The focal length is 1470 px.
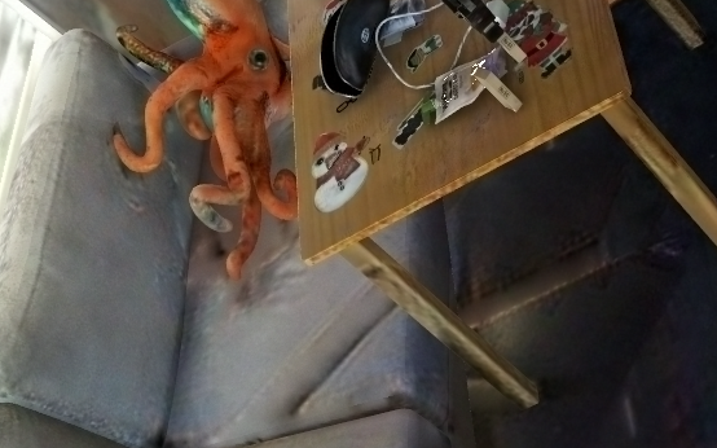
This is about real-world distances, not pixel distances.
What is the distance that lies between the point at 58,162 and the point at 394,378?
2.681 feet

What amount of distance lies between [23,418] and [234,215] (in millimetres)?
679

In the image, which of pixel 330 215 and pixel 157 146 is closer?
pixel 330 215

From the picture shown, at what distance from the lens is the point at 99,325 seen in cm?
280.3

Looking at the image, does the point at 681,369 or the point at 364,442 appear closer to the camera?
the point at 681,369

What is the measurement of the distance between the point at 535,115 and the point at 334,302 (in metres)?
1.01

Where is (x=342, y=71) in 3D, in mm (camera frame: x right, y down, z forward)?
(-23, -212, 2054)

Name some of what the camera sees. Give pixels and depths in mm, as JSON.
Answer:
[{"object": "black spectacle case", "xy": [357, 53], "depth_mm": 2062}, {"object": "packet", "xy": [456, 86], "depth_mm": 1955}, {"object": "wooden block", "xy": [506, 95], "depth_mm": 1866}]

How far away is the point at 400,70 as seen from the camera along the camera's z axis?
6.815 ft

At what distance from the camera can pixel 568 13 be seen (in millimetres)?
1919

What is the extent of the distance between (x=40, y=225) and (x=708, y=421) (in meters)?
1.34

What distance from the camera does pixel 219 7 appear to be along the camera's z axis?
2912 mm

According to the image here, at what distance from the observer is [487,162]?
187.2cm

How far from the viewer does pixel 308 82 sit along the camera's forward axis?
86.63 inches

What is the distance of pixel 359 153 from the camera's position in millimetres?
2041

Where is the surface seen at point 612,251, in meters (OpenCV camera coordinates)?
(0.410, 0.045, 2.388)

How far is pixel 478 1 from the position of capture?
67.52 inches

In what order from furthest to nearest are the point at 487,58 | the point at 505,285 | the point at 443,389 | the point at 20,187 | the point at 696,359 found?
the point at 20,187
the point at 443,389
the point at 505,285
the point at 696,359
the point at 487,58
